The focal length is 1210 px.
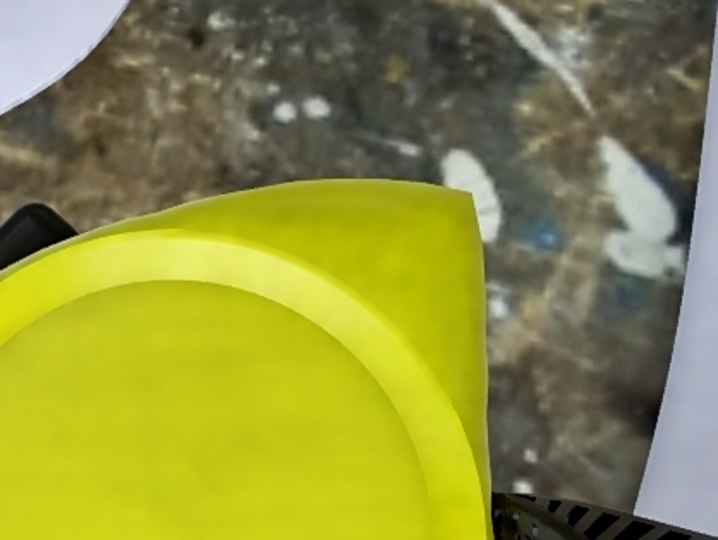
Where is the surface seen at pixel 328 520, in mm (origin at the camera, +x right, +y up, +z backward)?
(-3, -23, -112)

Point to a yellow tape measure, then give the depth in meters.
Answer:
(146, 465), 0.110 meters

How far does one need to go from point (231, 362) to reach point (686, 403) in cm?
14.9

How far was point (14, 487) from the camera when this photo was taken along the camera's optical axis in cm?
10.8

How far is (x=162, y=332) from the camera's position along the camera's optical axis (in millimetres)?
114

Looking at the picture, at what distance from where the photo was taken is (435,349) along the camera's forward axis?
11.5 centimetres

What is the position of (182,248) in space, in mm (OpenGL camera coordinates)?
(-17, 2, -115)

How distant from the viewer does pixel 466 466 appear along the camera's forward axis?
0.11m

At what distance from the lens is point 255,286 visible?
117 millimetres

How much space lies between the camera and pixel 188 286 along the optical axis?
11.6 centimetres

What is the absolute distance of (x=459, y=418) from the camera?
0.372 ft

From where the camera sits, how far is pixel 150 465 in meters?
0.11
